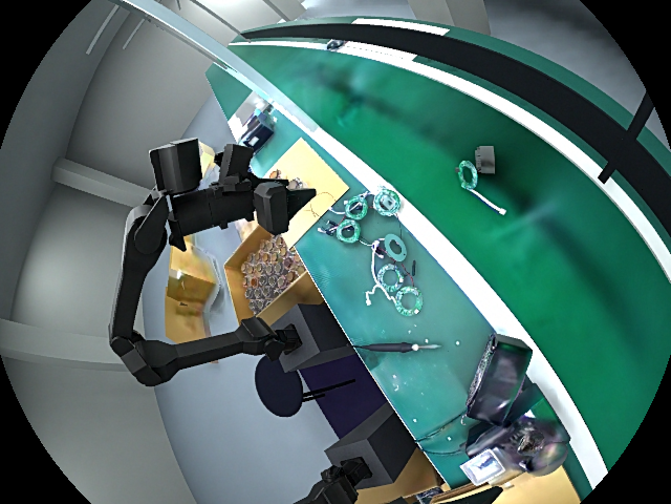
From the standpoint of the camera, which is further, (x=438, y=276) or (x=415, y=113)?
(x=415, y=113)

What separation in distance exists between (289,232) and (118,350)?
0.518 m

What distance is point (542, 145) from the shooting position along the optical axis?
34.5 cm

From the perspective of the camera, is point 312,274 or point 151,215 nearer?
point 151,215

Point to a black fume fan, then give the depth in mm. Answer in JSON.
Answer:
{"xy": [510, 370], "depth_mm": 234}

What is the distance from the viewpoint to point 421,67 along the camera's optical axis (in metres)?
0.540

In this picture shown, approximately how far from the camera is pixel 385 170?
0.554 metres

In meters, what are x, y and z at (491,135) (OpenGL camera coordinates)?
(0.346, 0.257, -0.416)

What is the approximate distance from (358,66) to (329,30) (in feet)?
0.711

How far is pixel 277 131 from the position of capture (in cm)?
84.8

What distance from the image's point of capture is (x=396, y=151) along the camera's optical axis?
54.4 cm

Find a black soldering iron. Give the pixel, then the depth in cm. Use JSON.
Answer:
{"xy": [402, 347], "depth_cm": 42.0}

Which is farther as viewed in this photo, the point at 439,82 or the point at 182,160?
the point at 439,82

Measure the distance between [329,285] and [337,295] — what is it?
0.033 m

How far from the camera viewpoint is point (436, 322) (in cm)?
41.5

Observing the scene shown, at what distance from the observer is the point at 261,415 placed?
5.009 ft

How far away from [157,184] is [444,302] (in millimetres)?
494

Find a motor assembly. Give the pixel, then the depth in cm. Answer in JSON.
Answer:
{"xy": [484, 154], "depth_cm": 37.1}

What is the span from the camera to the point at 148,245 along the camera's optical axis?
231 millimetres

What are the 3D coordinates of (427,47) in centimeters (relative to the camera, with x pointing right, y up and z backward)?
(22.9, 50.9, -42.0)
